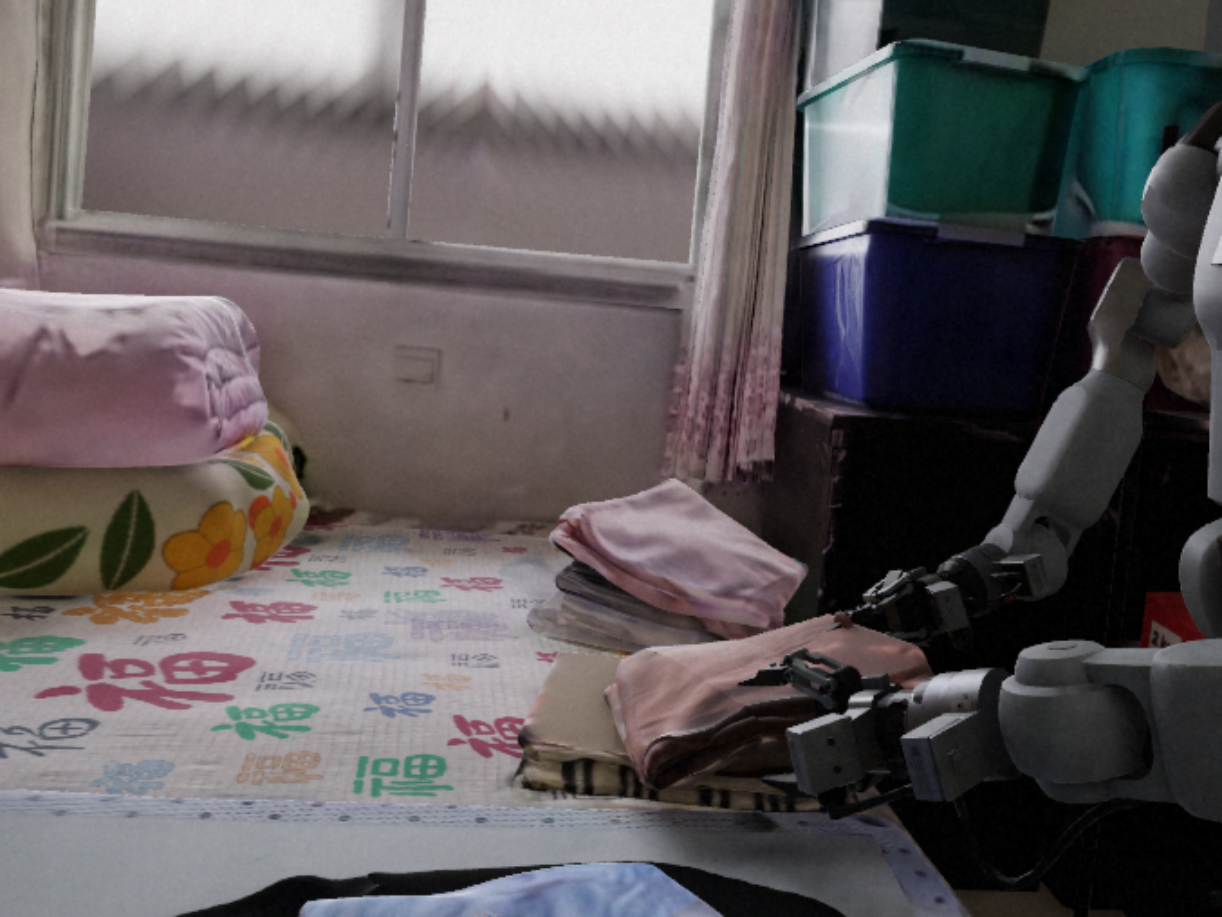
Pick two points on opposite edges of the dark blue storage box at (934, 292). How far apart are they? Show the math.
True span ~ 30.1 cm
Edge pixels: (920, 414), (943, 223)
Span in pixels = sqrt((943 - 920)**2 + (414 - 223)**2) = 192 px
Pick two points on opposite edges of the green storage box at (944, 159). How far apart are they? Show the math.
True span ~ 27.2 cm
Edge pixels: (944, 41), (944, 223)
Span in pixels = 223 - 41 = 182 px
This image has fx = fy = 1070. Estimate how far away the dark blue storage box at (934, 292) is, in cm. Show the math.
Distance from the camera = focal length * true span / span in pixels = 1070 * 30.1 / 192 = 167.7 cm
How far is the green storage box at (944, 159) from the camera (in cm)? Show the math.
Distance from the camera = focal length * true span / span in pixels = 1070 * 27.2 / 182 = 159.9 cm
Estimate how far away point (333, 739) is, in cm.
105.5
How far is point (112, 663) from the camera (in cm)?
122.3
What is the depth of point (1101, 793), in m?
0.682
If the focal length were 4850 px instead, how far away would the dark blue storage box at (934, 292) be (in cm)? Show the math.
Distance from the camera = focal length * true span / span in pixels = 4850 * 30.1 / 192 = 760.3 cm
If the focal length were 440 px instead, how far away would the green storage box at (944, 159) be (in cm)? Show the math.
Distance from the camera = focal length * true span / span in pixels = 440 * 27.2 / 182 = 65.8 cm
